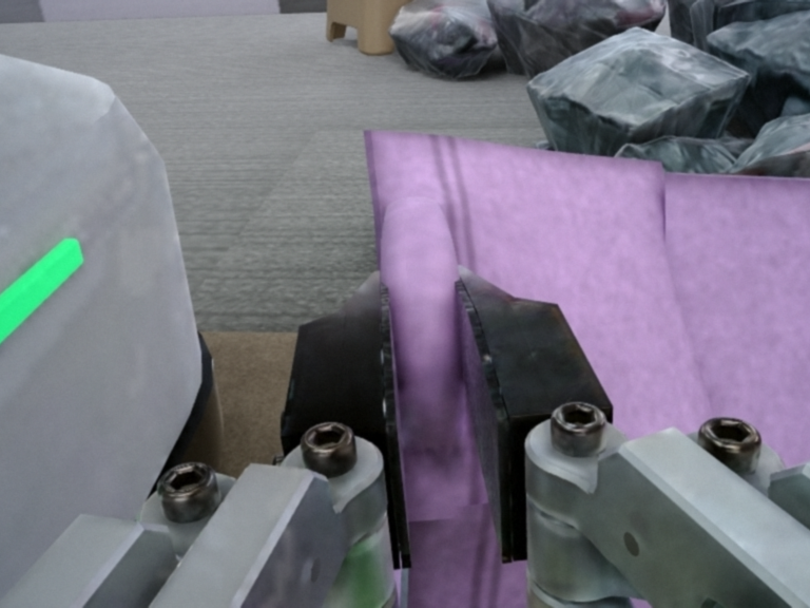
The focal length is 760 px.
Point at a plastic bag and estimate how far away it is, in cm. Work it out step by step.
Location: (682, 78)
Edges: (533, 107), (747, 71)
Apparent span = sqrt((747 - 533)**2 + (107 - 71)**2) = 217 px
Real span ~ 24.9 cm
Distance = focal length * real span / apparent span = 760 * 24.9 / 217 = 87.2 cm
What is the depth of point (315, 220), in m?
0.915
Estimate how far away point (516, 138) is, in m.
1.187
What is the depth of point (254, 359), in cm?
60.7
